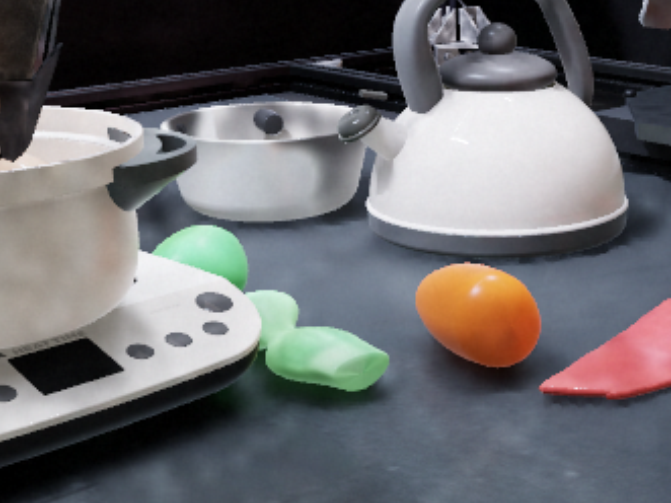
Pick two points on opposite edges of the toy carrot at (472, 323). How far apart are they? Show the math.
Physical size: about 3.3 cm
Opposite edges: (457, 354), (500, 269)
Apparent size = sqrt((500 - 457)^2 + (354 - 269)^2) = 95 px
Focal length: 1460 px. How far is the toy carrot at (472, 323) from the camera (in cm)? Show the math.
Distance = focal length * physical size / apparent size = 1460 * 3.3 / 95 = 50.7 cm
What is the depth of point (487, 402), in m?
0.480
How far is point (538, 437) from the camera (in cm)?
45.2
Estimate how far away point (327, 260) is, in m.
0.642
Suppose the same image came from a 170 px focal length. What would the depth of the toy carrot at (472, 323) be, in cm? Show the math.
Distance = focal length * physical size / apparent size = 170 * 3.3 / 95 = 5.9 cm
